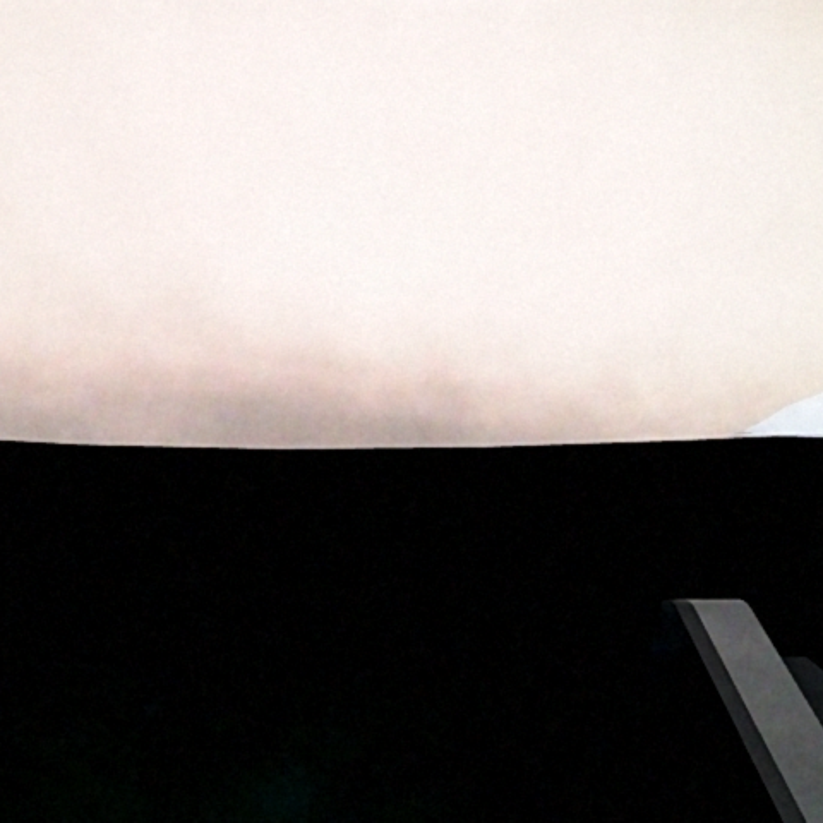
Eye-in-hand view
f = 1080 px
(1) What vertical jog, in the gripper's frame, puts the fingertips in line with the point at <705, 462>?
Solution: up by 12 mm
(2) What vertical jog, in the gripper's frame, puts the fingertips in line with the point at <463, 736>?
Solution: down by 28 mm
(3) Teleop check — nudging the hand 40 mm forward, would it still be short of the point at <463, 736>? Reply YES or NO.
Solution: NO
